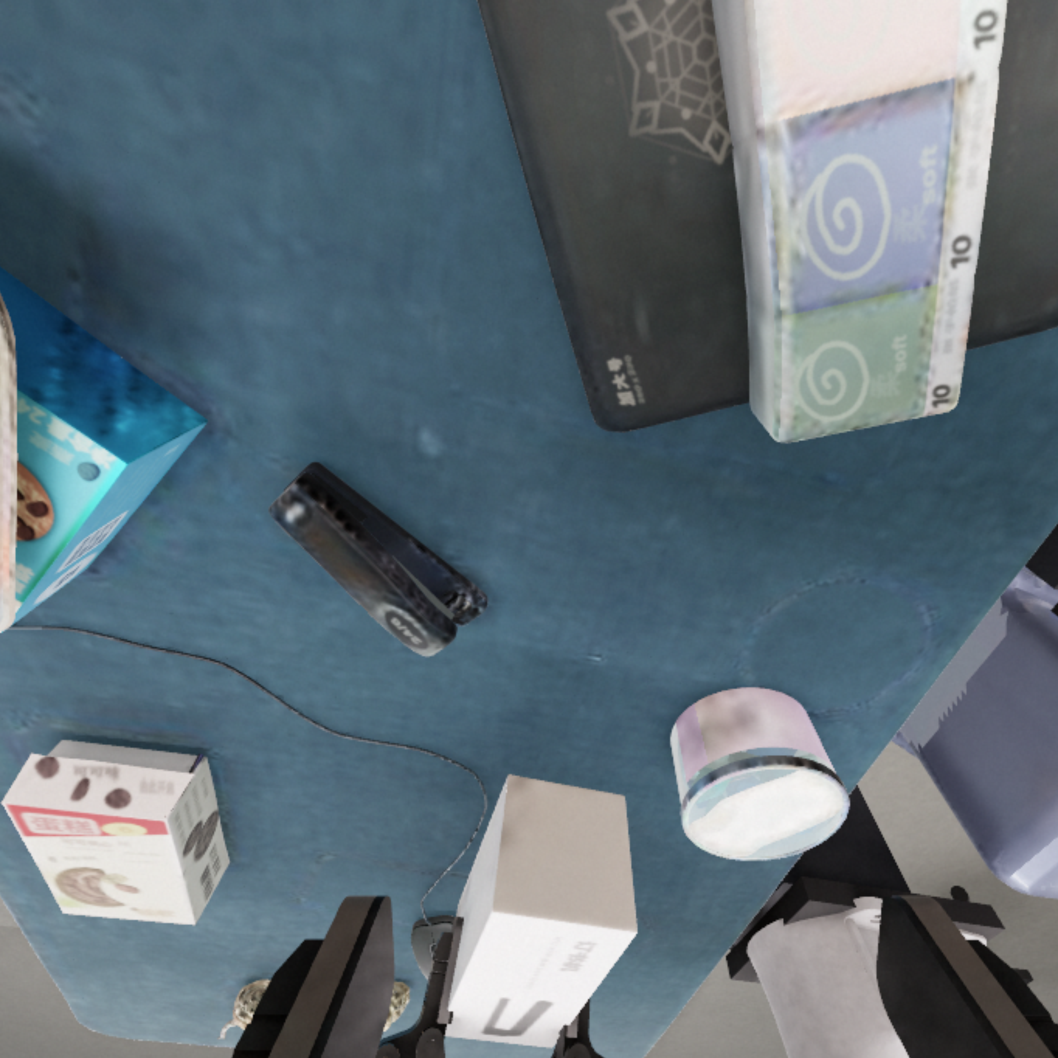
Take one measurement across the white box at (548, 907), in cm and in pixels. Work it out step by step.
Actual size: about 13.5 cm
Opposite edges: (533, 1045), (562, 785)
Size in the image = sqrt((562 - 533)^2 + (1045 - 785)^2) = 262 px
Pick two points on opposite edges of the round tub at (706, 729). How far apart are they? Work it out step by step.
Actual size: about 9.5 cm
Opposite edges: (672, 753), (812, 724)
Size in the image = sqrt((812 - 672)^2 + (753 - 724)^2) = 143 px
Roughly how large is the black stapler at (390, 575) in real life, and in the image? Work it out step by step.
Actual size: about 11.0 cm
Opposite edges: (283, 490), (457, 628)
Size in the image = sqrt((457 - 283)^2 + (628 - 490)^2) = 222 px
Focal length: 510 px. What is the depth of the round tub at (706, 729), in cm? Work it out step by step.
Distance = focal length * actual size / size in the image = 510 * 9.5 / 143 = 33.9 cm
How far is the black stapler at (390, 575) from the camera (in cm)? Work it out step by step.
Distance = focal length * actual size / size in the image = 510 * 11.0 / 222 = 25.3 cm
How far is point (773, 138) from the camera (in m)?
0.160
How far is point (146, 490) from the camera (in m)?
0.263
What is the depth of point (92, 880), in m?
0.374
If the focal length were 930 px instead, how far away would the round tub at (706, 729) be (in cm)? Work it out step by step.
Distance = focal length * actual size / size in the image = 930 * 9.5 / 143 = 61.8 cm
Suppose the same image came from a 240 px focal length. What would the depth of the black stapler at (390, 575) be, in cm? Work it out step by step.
Distance = focal length * actual size / size in the image = 240 * 11.0 / 222 = 11.9 cm
